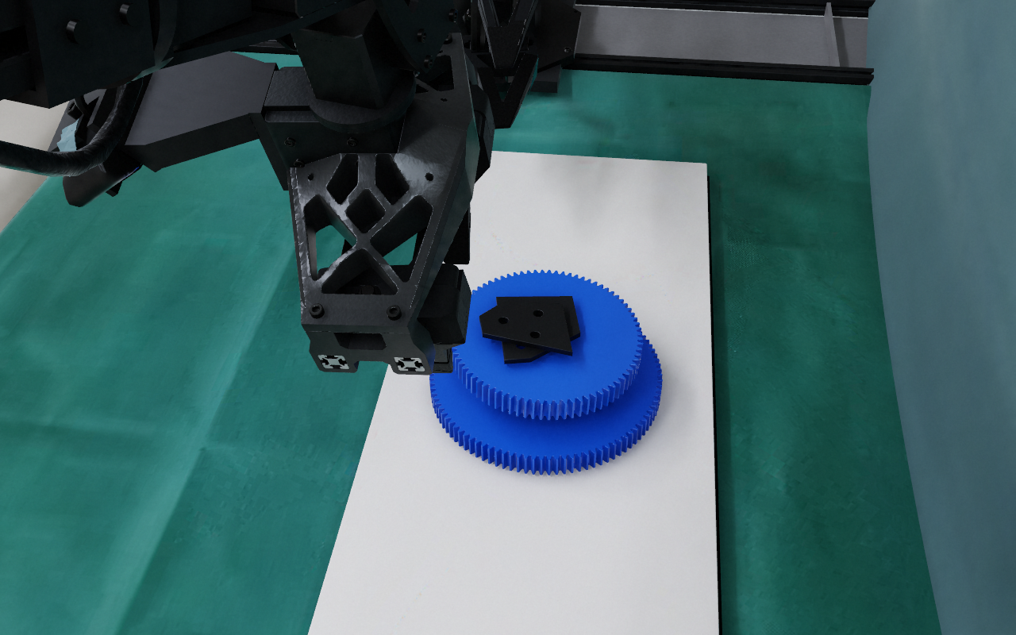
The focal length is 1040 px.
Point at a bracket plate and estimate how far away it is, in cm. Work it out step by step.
Position in the image: (556, 341)
Edge pixels: (484, 312), (568, 330)
Size in the image = √((568 − 484)² + (330 − 312)²) = 86 px
Actual size ≈ 5.3 cm
Depth = focal length × actual size / size in the image = 1040 × 5.3 / 86 = 64.1 cm
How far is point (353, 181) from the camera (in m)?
0.40
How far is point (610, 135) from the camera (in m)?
0.93
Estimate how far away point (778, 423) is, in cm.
67.7
